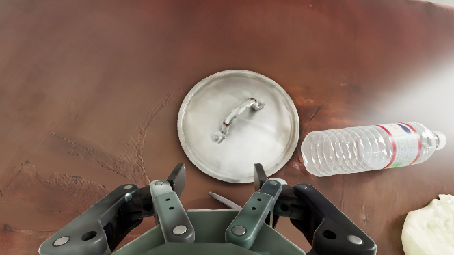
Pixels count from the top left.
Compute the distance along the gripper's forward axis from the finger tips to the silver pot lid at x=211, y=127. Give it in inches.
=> About 5.4 in, forward only.
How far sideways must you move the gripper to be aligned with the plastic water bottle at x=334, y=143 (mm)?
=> 141 mm to the right, approximately.
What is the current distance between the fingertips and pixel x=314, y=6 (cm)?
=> Approximately 41.7 cm.
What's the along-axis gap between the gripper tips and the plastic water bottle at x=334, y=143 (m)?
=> 0.075 m or so.
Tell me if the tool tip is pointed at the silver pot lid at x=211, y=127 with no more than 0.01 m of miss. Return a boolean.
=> False
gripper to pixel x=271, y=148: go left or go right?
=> Right!
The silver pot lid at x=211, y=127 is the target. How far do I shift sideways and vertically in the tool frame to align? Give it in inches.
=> It's 0.8 in to the left and 0.5 in up.
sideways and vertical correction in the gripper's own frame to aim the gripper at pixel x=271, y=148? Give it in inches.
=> In the tool frame, pointing the fingers straight at pixel x=271, y=148 calls for a shift of 2.8 in to the right and 0.7 in down.
